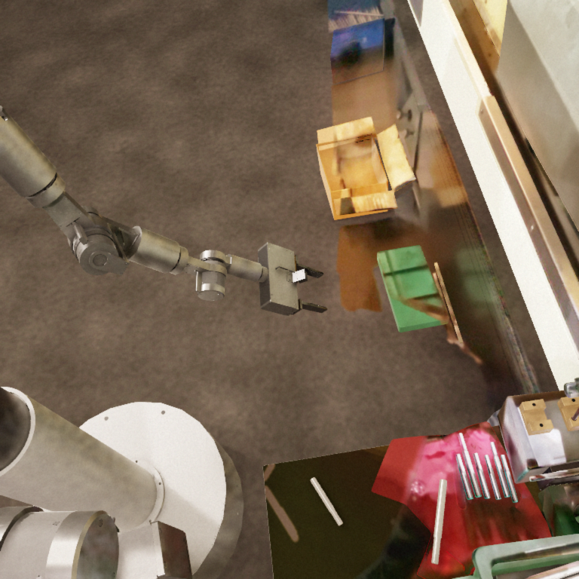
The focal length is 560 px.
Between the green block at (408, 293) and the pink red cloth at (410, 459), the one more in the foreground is the pink red cloth.
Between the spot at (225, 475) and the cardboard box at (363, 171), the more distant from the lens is the cardboard box at (363, 171).
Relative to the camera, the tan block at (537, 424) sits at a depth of 0.81 metres.
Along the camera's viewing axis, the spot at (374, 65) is 2.43 metres out.
